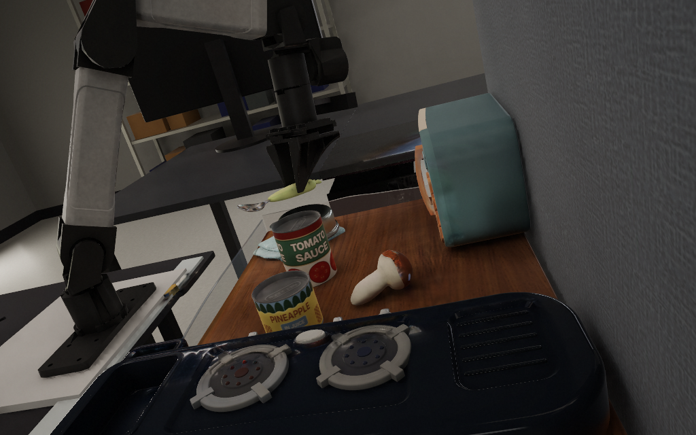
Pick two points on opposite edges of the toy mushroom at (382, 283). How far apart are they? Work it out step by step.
True span: about 6.7 cm
Endpoints: (368, 301), (405, 256)
Span in pixels = sqrt((405 - 368)^2 + (301 - 256)^2) = 58 px
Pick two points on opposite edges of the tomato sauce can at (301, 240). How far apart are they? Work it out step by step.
True span: about 10.5 cm
Endpoints: (292, 214), (319, 285)
Span in pixels = sqrt((319 - 292)^2 + (285 - 214)^2) = 76 px
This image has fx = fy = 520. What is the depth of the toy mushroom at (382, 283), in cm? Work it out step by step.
Distance = focal length * true span / span in pixels = 520 * 6.7 / 58 = 60.1 cm
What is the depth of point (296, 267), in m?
0.662
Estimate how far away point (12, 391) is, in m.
0.619
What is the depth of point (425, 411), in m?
0.354
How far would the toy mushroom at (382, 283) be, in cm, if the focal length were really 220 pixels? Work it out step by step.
Distance = focal length * true span / span in pixels = 220 * 6.7 / 58 = 25.4 cm
